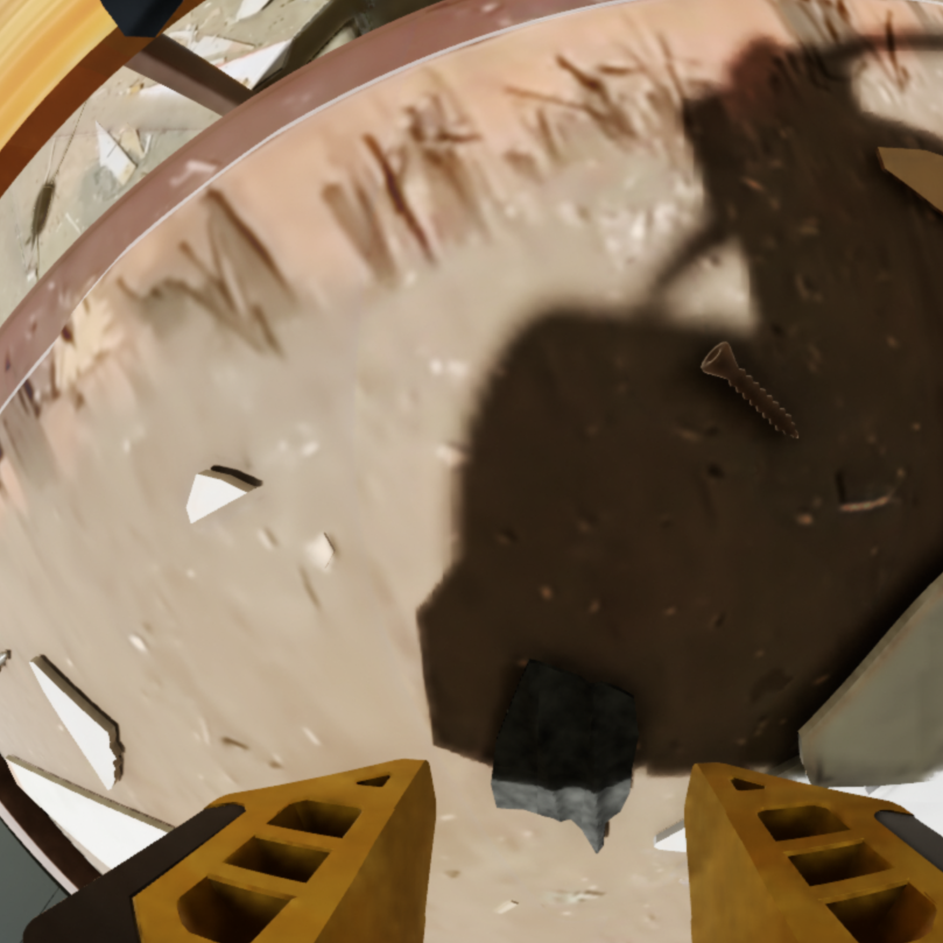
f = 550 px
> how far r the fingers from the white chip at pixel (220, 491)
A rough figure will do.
0.08 meters.
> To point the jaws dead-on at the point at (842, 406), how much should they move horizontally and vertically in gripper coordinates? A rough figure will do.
0.05 meters right, 0.06 meters up.
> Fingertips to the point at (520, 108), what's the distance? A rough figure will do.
0.11 meters.
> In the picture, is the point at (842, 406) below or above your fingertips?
Above.
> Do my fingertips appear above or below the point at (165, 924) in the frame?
Above.
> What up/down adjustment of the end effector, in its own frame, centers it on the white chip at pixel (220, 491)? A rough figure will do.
0.05 meters up.
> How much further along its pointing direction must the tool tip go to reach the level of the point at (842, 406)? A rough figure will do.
0.02 meters.
